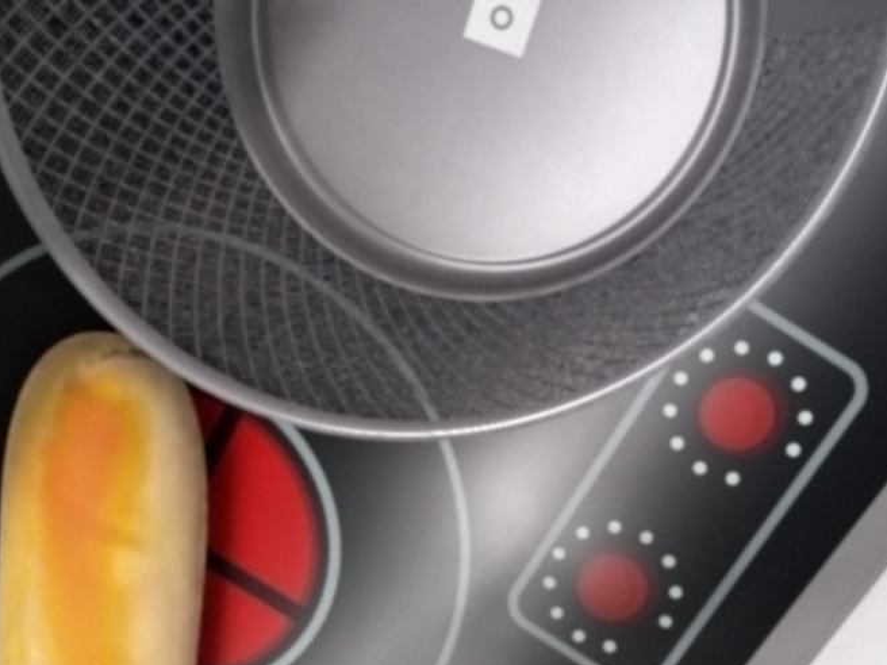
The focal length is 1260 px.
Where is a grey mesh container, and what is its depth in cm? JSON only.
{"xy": [532, 172], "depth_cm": 21.5}
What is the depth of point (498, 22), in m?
0.209
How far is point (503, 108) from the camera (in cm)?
21.3
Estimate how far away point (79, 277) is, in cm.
17.5
